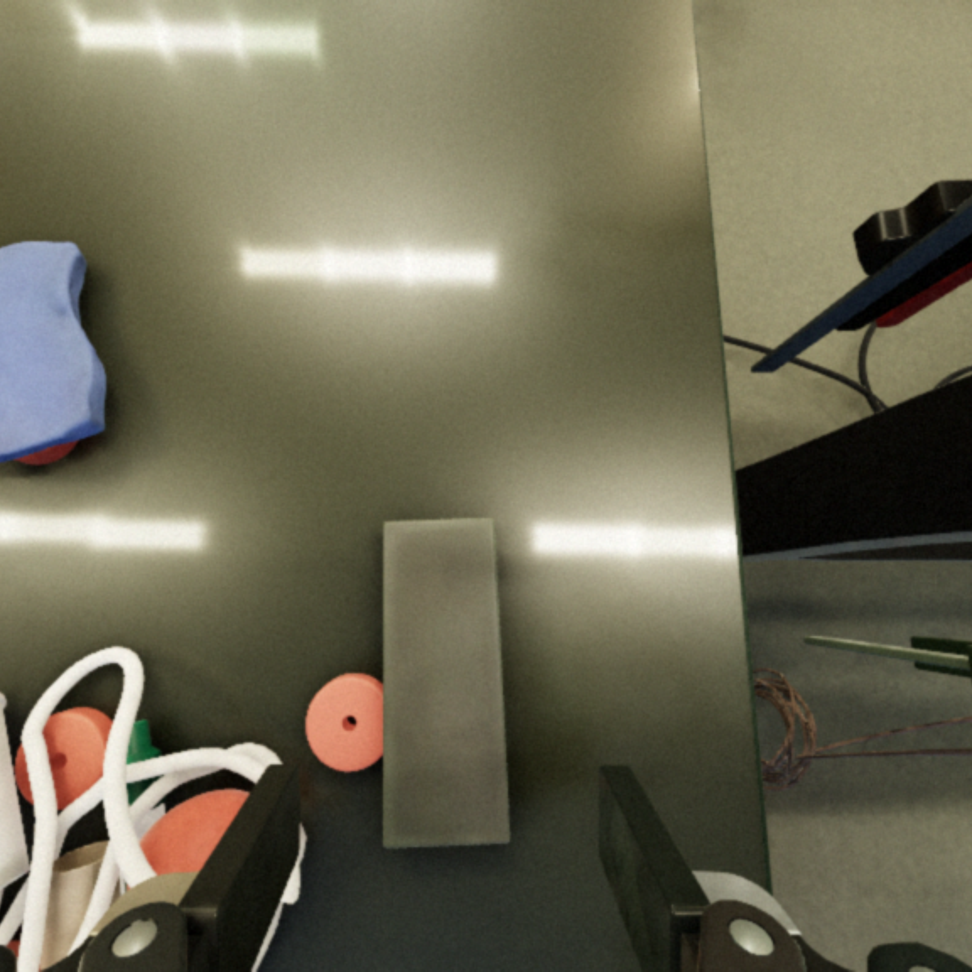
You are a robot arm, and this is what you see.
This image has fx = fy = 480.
Give me the longest visible dimension of the dark grey block @ (431, 594).
A: 12.0 cm
B: 29.5 cm
C: 18.8 cm
D: 46.1 cm
A

Quick one: is the dark grey block @ (431, 594) under 2 cm wide?
A: Yes
B: No
B

Depth estimate for the red disc @ (355, 697), please.
A: 73.5 cm
B: 38.5 cm
C: 20.1 cm
C

How far from the camera would you say the dark grey block @ (431, 594) is?
A: 33.3 cm
B: 19.5 cm
B

